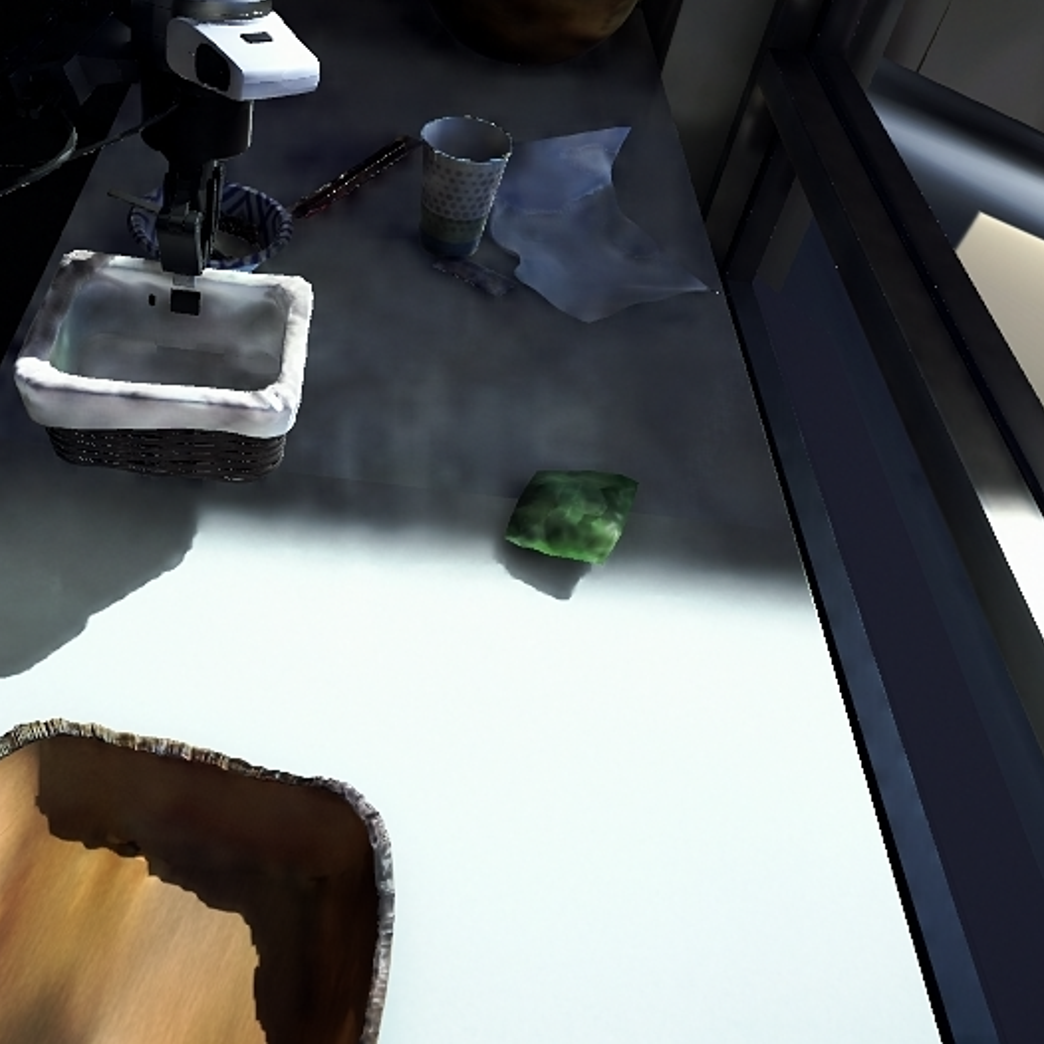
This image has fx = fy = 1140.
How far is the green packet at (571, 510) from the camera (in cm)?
88.7
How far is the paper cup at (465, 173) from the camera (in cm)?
108.3
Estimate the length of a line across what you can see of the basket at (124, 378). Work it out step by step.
Real size: about 18.4 cm
Opposite edges: (20, 351), (301, 385)
Size in the image = sqrt((301 - 20)^2 + (385 - 351)^2) = 283 px
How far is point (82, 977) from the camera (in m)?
0.581
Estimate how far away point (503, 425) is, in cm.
95.6
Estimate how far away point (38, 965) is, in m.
0.582
